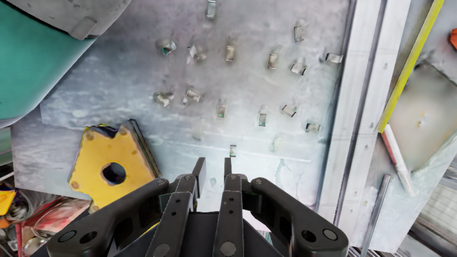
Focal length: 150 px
In the gripper's forward direction, the gap from the tips to the metal profile located at 351,77 measures 3.9 cm.
The thin metal rod lies to the gripper's right.
To center on the long yellow strip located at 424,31, the arm must translate right.
For the fingertips to be even with the long yellow strip, the arm must advance 4.3 cm.
